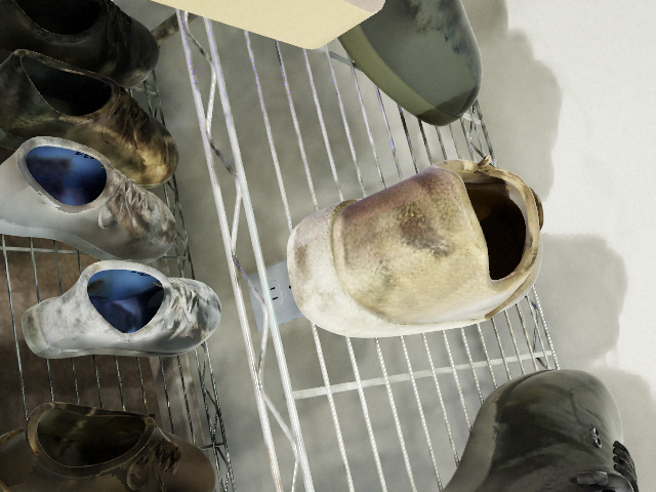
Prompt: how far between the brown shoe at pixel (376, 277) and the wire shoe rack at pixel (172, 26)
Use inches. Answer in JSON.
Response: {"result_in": 29.8}

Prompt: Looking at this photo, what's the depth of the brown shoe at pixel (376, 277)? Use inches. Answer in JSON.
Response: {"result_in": 15.4}

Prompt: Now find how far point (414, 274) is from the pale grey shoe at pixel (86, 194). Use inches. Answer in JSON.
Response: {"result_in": 22.4}

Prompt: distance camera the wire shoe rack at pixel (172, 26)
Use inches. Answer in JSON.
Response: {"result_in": 40.8}

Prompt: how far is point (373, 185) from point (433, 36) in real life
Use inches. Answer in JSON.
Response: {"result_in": 13.8}

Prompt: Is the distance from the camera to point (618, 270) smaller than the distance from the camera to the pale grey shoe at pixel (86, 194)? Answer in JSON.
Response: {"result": true}

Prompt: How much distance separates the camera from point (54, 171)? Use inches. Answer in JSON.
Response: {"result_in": 31.6}

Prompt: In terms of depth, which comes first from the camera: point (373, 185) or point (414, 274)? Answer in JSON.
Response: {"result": "point (414, 274)"}

